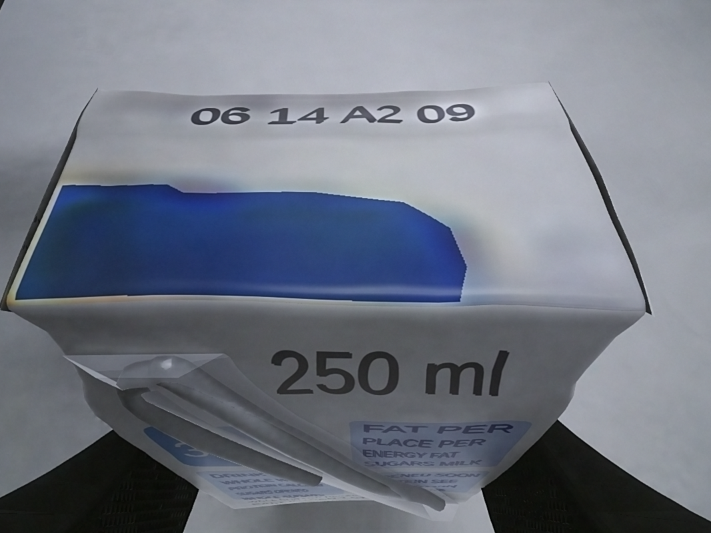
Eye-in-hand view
the white drink carton near column 163, row 257 camera depth (millimeters) = 53
measured depth of point column 190, row 505 (millimeters) = 109
distance from camera to point column 306, row 282 (millimeters) = 51
